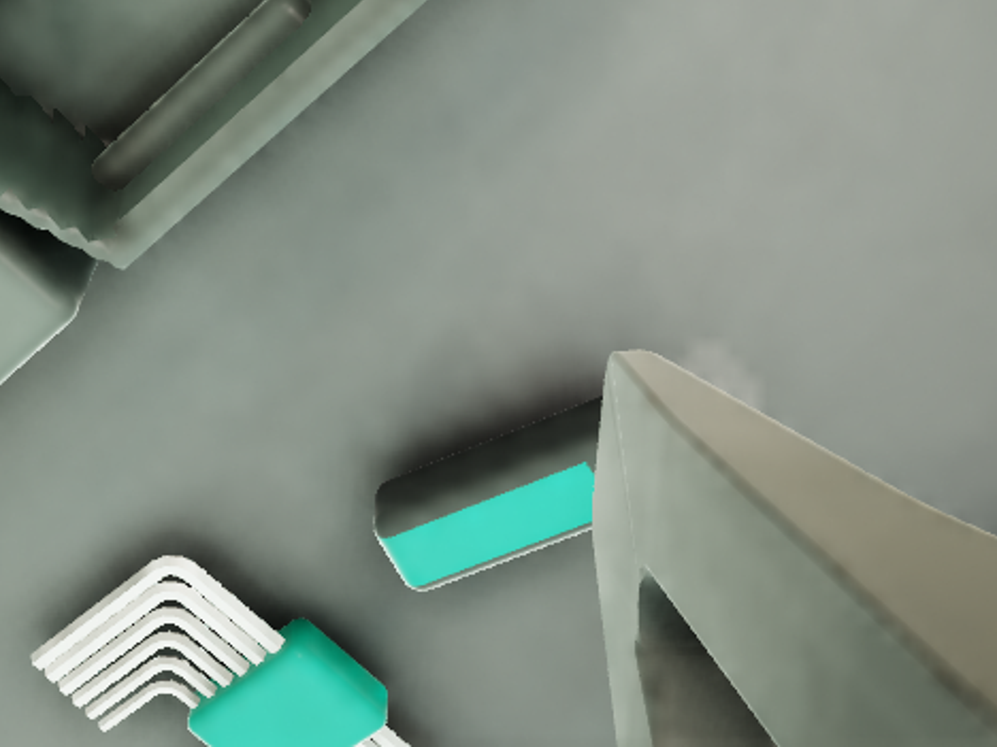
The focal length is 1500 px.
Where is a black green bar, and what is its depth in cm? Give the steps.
Pixel: (416, 511)
Opposite edges: (479, 443), (523, 554)
Size in pixels = sqrt((523 - 479)^2 + (554 - 443)^2) = 119 px
Physical size ≈ 1.6 cm
Depth = focal length * physical size / size in pixels = 1500 * 1.6 / 119 = 20.2 cm
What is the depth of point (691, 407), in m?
0.078
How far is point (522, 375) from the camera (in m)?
0.202
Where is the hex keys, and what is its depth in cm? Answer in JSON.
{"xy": [303, 669], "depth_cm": 21.5}
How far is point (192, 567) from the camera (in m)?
0.212
